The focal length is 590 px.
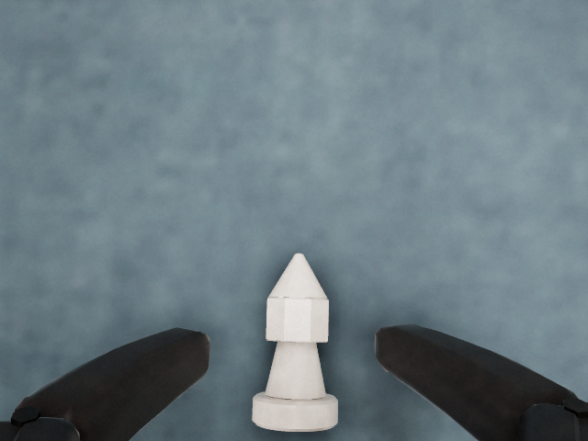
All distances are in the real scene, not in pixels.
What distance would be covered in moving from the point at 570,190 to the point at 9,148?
0.16 metres

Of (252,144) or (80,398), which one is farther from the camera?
(252,144)

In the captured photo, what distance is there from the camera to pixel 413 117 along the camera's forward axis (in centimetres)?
16.6

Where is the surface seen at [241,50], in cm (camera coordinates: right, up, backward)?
(-1.5, 4.9, -16.7)

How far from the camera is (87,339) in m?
0.16

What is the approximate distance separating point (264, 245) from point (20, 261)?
69mm

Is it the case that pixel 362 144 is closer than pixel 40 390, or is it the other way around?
pixel 40 390

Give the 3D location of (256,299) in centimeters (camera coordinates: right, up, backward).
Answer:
(-1.0, -2.2, -16.5)

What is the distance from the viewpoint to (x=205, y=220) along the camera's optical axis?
16.6 centimetres

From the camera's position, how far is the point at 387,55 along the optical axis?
0.17 meters

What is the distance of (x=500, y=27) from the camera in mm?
167

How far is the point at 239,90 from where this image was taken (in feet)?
0.55

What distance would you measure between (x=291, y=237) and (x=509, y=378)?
0.08m

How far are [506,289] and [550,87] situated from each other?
0.192ft

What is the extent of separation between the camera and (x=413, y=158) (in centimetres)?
16.6

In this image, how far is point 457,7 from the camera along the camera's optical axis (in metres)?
0.17
